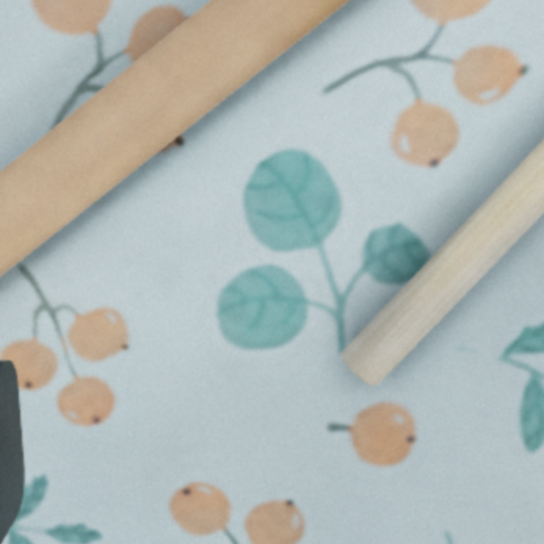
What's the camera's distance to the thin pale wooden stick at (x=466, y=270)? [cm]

37.9 centimeters

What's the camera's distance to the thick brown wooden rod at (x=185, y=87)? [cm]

36.0 centimeters

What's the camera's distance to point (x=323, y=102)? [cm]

38.7 centimeters

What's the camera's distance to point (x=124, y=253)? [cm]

40.1 centimeters

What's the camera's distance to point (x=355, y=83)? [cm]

38.5 centimeters

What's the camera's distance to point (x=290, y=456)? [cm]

41.7 centimeters

